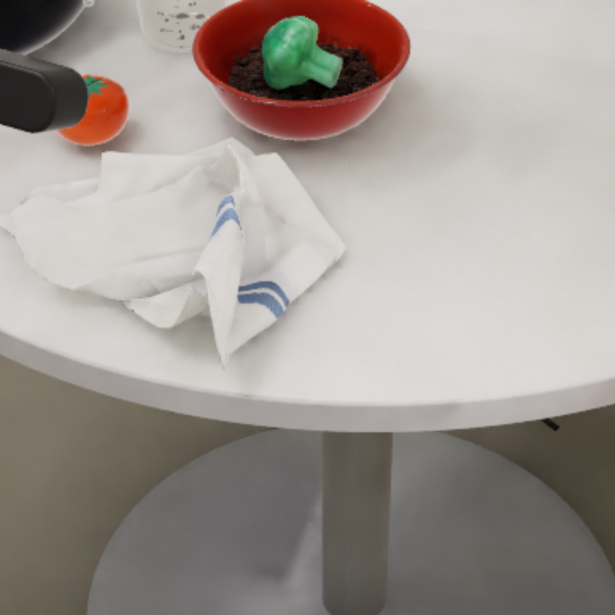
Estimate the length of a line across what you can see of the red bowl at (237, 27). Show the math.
Real size ≈ 14.7 cm
Edge pixels: (200, 69), (401, 69)
Apparent size = 401 - 200 = 201 px
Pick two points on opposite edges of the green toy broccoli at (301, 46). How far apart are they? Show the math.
Real size ≈ 5.0 cm
Edge pixels: (301, 16), (303, 84)
Apparent size = √((303 - 301)² + (84 - 16)²) = 68 px
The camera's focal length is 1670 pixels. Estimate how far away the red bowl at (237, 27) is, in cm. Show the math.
Depth = focal length · real size / apparent size = 1670 · 14.7 / 201 = 122.1 cm
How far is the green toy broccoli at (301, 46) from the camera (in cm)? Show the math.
Depth = focal length · real size / apparent size = 1670 · 5.0 / 68 = 122.8 cm
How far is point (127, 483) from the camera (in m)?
2.046
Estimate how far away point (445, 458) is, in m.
2.039
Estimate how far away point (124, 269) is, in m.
1.104
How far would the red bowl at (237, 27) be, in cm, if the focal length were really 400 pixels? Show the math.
Depth = focal length · real size / apparent size = 400 · 14.7 / 201 = 29.3 cm
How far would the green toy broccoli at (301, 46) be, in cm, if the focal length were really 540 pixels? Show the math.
Depth = focal length · real size / apparent size = 540 · 5.0 / 68 = 39.7 cm
